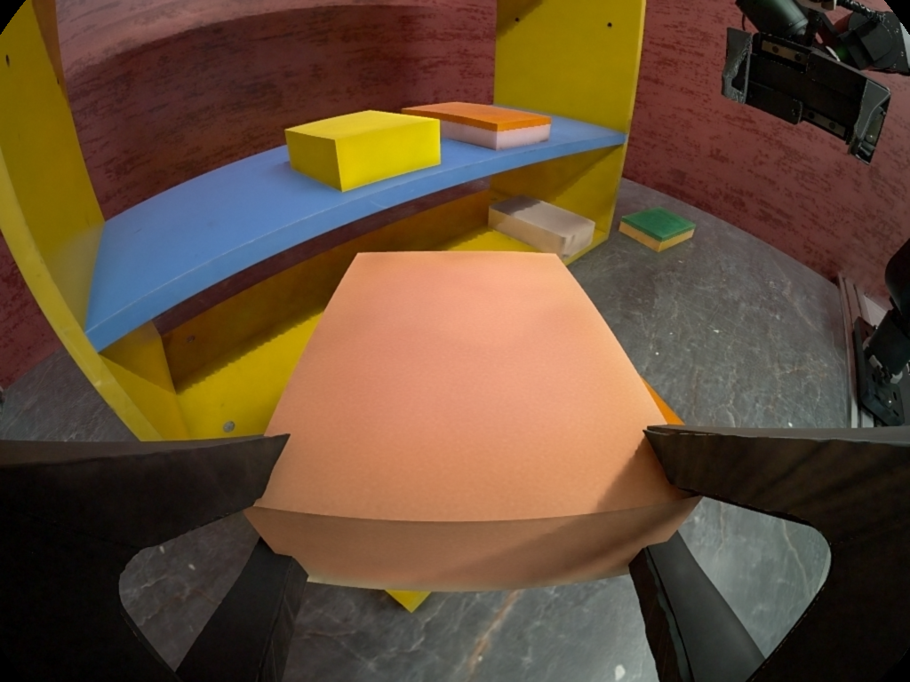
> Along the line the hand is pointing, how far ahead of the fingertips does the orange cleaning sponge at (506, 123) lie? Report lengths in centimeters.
19.8 centimeters more.
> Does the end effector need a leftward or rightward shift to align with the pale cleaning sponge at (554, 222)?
Should be right.
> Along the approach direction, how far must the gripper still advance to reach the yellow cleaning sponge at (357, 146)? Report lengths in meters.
I'd say 0.127 meters.
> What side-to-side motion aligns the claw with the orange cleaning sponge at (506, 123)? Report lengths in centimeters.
3.4 centimeters to the right, approximately.
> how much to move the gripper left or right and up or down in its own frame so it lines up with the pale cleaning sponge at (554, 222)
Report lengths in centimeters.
Shift 10.7 centimeters to the right and 8.4 centimeters up.
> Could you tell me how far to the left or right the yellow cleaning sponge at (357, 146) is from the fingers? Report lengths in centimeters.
Estimate: 5.4 centimeters to the left.
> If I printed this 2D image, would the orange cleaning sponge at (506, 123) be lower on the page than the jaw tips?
No.
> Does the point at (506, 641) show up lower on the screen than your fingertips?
Yes.
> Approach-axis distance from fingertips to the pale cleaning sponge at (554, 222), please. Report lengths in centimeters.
Still 34.6 centimeters.
